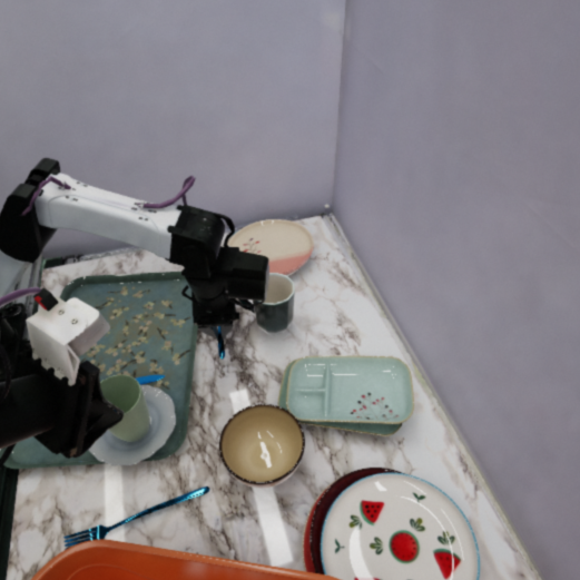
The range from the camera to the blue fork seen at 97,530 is 62.4 centimetres.
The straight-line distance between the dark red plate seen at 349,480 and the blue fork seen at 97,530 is 38.3 centimetres.
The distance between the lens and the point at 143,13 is 82.1 centimetres.
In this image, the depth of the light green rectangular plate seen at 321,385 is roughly 77.5 centimetres.
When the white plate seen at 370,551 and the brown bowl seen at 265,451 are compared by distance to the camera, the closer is the white plate.
